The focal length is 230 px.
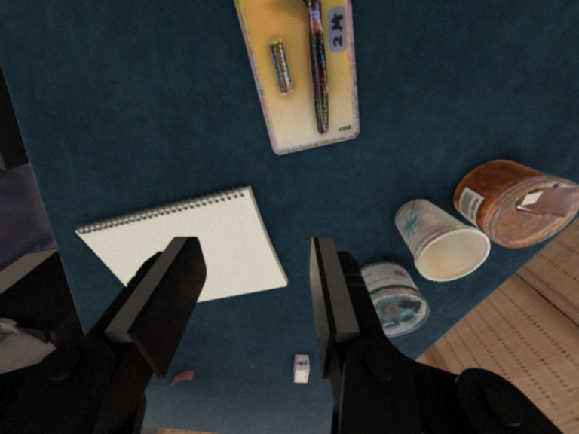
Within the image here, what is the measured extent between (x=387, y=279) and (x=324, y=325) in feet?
1.008

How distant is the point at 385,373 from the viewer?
0.132 ft

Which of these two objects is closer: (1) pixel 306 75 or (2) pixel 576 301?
(1) pixel 306 75

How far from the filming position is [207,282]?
0.367 meters

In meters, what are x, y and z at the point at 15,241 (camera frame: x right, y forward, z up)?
(-0.531, 0.439, -0.047)

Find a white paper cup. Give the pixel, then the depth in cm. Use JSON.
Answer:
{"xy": [438, 246], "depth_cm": 29.4}

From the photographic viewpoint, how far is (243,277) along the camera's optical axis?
0.362 meters

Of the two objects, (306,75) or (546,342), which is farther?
(546,342)

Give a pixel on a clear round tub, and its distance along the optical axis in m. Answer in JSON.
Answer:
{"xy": [380, 277], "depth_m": 0.331}

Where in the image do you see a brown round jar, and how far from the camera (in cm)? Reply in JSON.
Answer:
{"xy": [467, 197], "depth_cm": 27.3}

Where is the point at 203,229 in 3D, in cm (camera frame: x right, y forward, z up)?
(-11.8, 31.2, -1.7)

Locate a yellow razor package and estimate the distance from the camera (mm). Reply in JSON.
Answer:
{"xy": [292, 56], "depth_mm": 214}

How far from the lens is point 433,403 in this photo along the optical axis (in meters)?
0.042

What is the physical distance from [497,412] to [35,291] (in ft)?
2.514

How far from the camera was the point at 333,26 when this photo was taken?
20.3 cm

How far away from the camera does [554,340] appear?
649 millimetres

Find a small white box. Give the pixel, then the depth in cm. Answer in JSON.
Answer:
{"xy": [302, 359], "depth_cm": 49.1}

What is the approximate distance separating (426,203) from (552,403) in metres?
0.834

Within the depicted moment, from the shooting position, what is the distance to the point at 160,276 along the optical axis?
0.206 feet

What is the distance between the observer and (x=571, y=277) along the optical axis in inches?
25.41

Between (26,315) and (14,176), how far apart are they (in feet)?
0.920

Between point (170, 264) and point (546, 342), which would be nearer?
point (170, 264)
